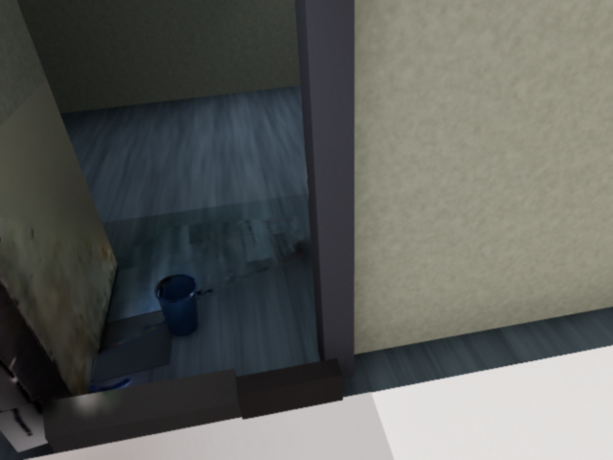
checking depth order, the point at column 186, row 160 or the blue waste bin @ column 176, row 301 nearer the camera? Tell me briefly.
That would be the blue waste bin @ column 176, row 301.

Work out how far the point at column 388, row 9 is from the camera's viewpoint. Report lengths in cm. Tell me briefly.
Roughly 103 cm.

So which is further, the point at column 539, row 216 or the point at column 263, row 346? Tell me briefly.
The farther one is the point at column 263, row 346.

